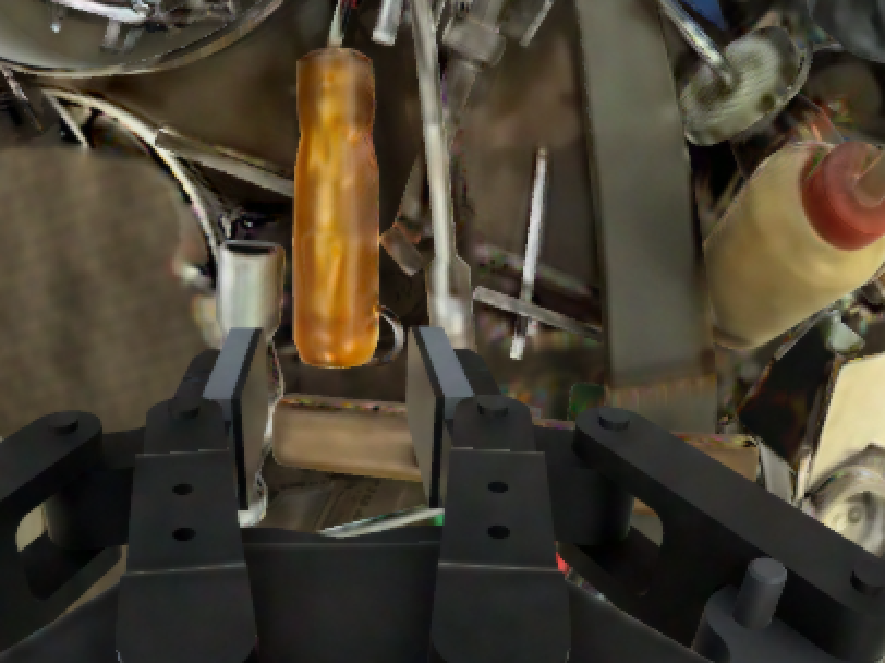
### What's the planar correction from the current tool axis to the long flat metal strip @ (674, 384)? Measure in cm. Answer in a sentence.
Move the gripper 10.3 centimeters right and 2.7 centimeters down.

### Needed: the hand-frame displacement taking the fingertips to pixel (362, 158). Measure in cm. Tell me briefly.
0.8 centimeters right, 3.7 centimeters up and 7.0 centimeters forward, gripper frame.

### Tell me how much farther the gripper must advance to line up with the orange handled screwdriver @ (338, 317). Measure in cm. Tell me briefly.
Around 5.8 centimeters forward.

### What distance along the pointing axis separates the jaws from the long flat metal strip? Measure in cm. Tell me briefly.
Estimated 5.1 centimeters.

